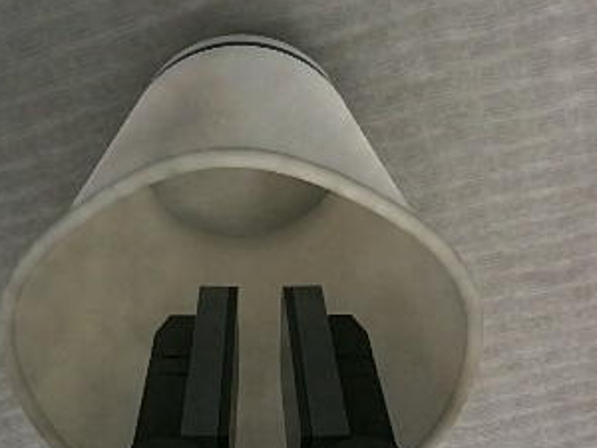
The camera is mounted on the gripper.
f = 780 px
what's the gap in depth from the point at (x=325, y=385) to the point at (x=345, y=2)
around 6.3 centimetres

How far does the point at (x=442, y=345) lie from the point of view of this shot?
around 13.2 centimetres

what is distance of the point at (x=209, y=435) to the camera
around 10.5 centimetres

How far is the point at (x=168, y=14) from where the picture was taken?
around 17.6 centimetres

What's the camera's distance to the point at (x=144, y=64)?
around 18.2 centimetres

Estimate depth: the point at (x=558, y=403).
around 24.9 centimetres

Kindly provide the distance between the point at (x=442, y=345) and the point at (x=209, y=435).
around 4.6 centimetres

